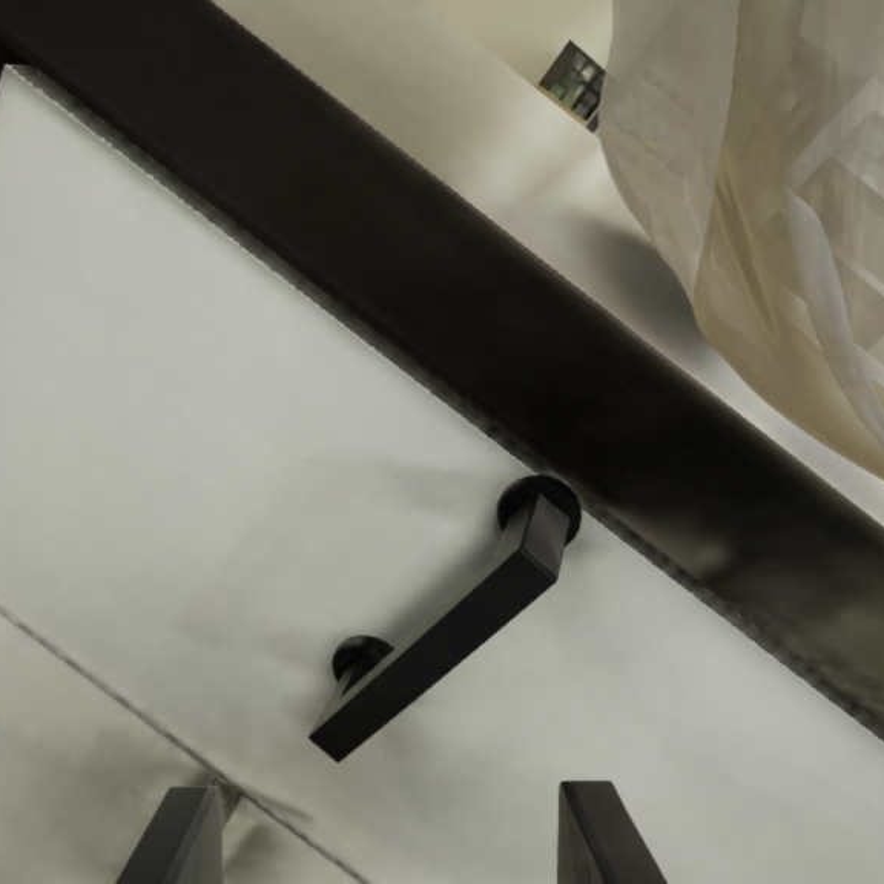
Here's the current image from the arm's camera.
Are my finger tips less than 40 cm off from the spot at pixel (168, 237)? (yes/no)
yes
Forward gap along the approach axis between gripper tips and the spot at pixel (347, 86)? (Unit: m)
Approx. 0.074 m.
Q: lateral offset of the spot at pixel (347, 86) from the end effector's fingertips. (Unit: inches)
Estimate: 0.4 in to the left.
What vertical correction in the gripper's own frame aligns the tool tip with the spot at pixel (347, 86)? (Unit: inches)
You'd move 5.2 in up.
